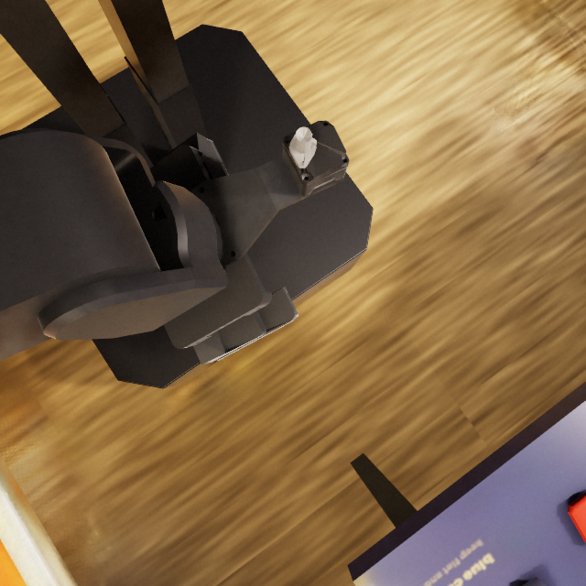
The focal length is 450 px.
Ranking the spot at pixel 280,265 and the spot at pixel 216,186 by distance from the camera, which comes out farther?
the spot at pixel 280,265
Ranking the spot at pixel 75,258 and the spot at pixel 37,33 by distance from the camera, which comes out farther?
the spot at pixel 37,33
Ranking the spot at pixel 47,31 and the spot at pixel 100,154 by distance from the camera, which comes out farther?
the spot at pixel 47,31
is the spot at pixel 320,265 further away than 400mm from cam
yes
